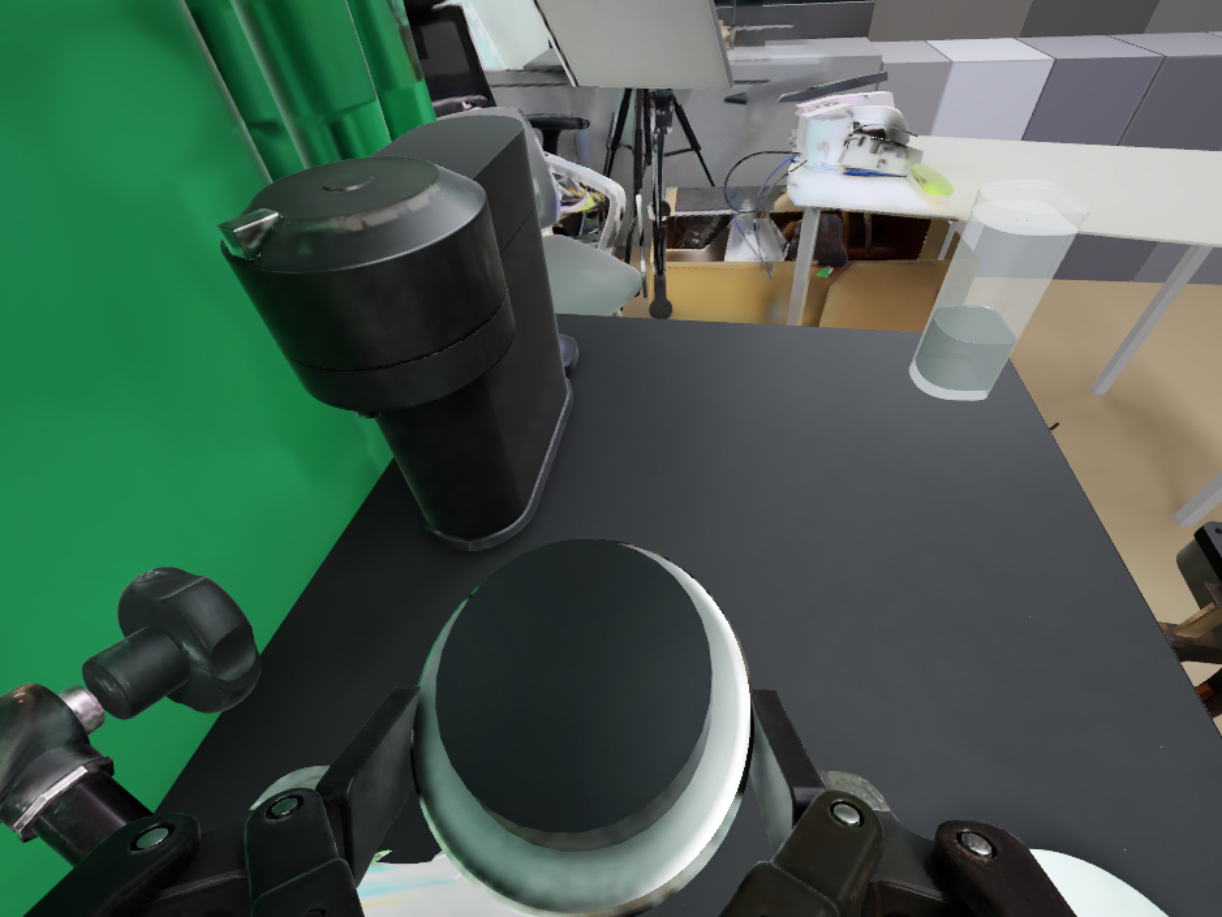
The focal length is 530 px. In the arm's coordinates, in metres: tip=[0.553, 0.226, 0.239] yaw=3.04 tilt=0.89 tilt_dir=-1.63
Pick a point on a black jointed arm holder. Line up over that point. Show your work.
Black jointed arm holder: pixel (72, 810)
Going straight down, the gripper lands at: (629, 849)
Error right in the image: about -0.175 m
Error up in the image: about -0.018 m (measured parallel to the ground, though from here the point appears above the landing spot)
Image right, in the arm's axes = (cos(yaw), sin(yaw)) = (cos(3.04), sin(3.04)) = (-0.995, 0.101)
Image up, in the arm's axes = (-sin(yaw), cos(yaw)) = (-0.101, -0.995)
Move = error right * image right + error up * image up = -0.175 * (-0.995, 0.101) + (-0.018) * (-0.101, -0.995) = (0.176, 0.000) m
New position = tip + move = (0.553, 0.226) + (0.176, 0.000) = (0.729, 0.226) m
Length of the move = sqrt(0.176^2 + 0.000^2) = 0.176 m
Lined up to begin with (within 0.02 m)? 0.176 >= 0.02, so no
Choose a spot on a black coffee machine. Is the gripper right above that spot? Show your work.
Black coffee machine: pixel (434, 327)
Going straight down, the gripper lands at: (629, 849)
Error right in the image: about -0.100 m
Error up in the image: about 0.203 m
Image right, in the arm's axes = (cos(yaw), sin(yaw)) = (cos(3.04), sin(3.04)) = (-0.995, 0.101)
Image up, in the arm's axes = (-sin(yaw), cos(yaw)) = (-0.101, -0.995)
Move = error right * image right + error up * image up = -0.100 * (-0.995, 0.101) + 0.203 * (-0.101, -0.995) = (0.079, -0.212) m
New position = tip + move = (0.553, 0.226) + (0.079, -0.212) = (0.632, 0.014) m
Length of the move = sqrt(0.079^2 + (-0.212)^2) = 0.226 m
Lined up (within 0.02 m)? 0.226 >= 0.02, so no
